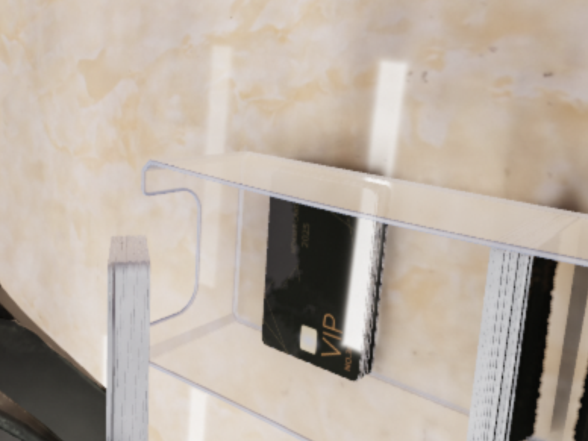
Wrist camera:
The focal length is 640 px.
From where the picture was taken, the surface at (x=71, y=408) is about 240 millimeters away.
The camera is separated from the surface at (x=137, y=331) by 188 millimeters.
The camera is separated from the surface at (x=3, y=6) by 427 millimeters.
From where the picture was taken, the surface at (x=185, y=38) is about 330 millimeters away.
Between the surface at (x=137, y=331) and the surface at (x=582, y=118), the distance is 165 millimeters.
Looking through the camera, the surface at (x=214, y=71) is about 322 millimeters away.
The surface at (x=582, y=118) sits 226 millimeters from the camera.
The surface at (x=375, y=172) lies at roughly 277 millimeters from the camera.
